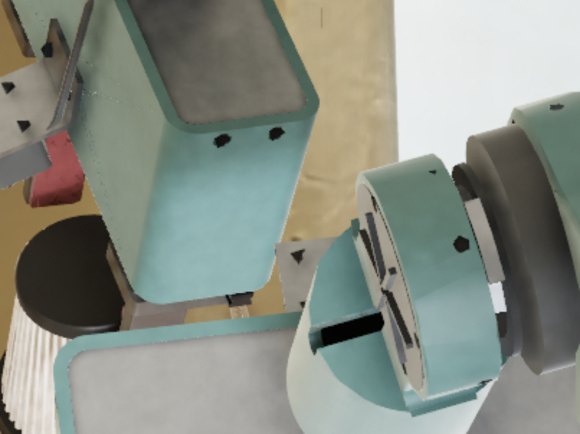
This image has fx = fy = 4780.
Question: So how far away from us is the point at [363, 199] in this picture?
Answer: ~1.03 m

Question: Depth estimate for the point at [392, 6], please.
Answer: ~1.61 m

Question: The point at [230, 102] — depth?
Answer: ~1.33 m

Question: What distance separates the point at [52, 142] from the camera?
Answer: ~1.48 m

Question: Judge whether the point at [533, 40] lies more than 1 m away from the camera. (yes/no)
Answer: Yes

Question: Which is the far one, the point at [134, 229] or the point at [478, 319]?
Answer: The point at [134, 229]

